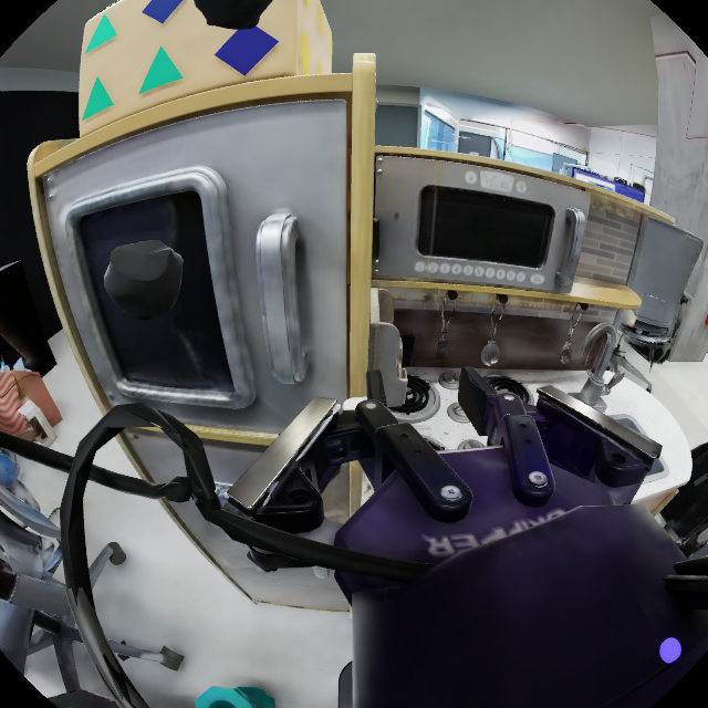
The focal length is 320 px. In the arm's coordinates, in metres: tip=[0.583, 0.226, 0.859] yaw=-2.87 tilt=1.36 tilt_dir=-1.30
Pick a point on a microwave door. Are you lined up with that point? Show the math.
Microwave door: pixel (455, 245)
Where the gripper would land if it went straight down: (363, 629)
Error right in the image ≈ 0.101 m
Error up in the image ≈ 0.272 m
Image right, in the arm's axes = (cos(yaw), sin(yaw)) = (cos(-2.87), sin(-2.87)) = (-0.963, -0.268)
Image up, in the arm's axes = (-sin(yaw), cos(yaw)) = (0.268, -0.963)
Move = error right * image right + error up * image up = 0.101 * (-0.963, -0.268) + 0.272 * (0.268, -0.963) = (-0.024, -0.289) m
Goal = tip + move = (0.583, 0.226) + (-0.024, -0.289) = (0.559, -0.063) m
Distance to move = sqrt((-0.024)^2 + (-0.289)^2) = 0.290 m
Lined up (within 0.02 m)? 0.290 >= 0.02, so no
